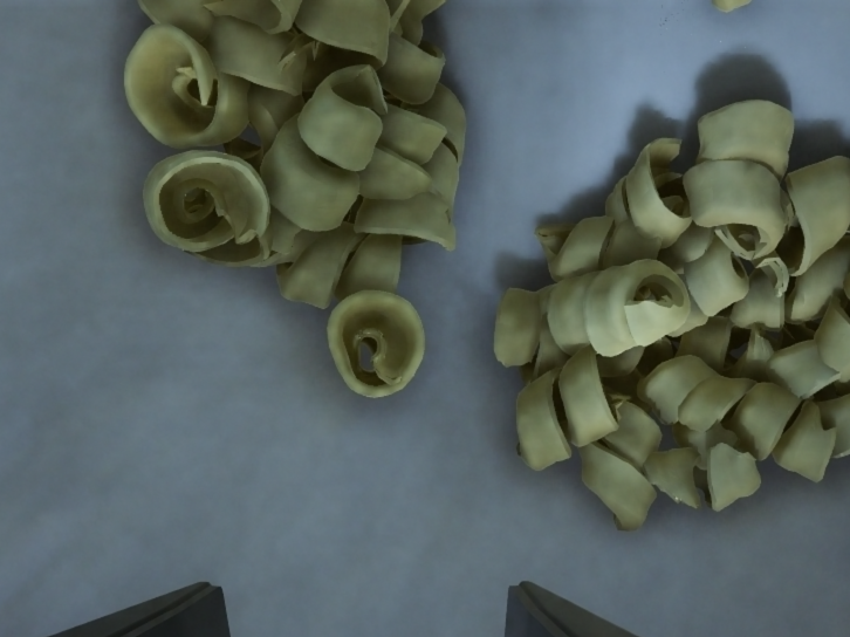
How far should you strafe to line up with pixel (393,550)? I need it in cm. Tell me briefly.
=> It's 0.1 cm right.
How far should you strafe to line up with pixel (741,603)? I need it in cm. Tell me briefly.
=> It's 6.9 cm right.
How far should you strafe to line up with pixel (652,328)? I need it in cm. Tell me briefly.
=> It's 5.0 cm right.
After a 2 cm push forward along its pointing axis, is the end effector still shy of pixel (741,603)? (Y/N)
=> Y
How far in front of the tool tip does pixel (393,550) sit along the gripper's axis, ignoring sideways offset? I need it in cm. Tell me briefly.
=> Pixel (393,550): 6.6 cm.
